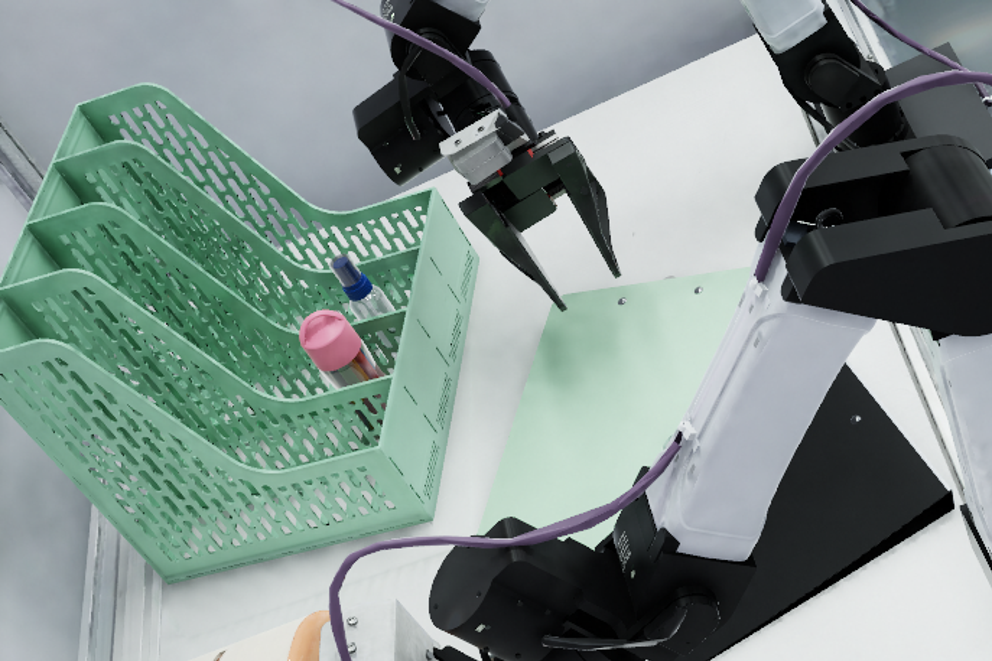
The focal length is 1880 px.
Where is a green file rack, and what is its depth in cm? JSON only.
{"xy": [64, 311], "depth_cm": 148.9}
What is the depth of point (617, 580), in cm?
106.4
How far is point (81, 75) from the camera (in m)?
1.813
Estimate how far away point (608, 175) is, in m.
1.776
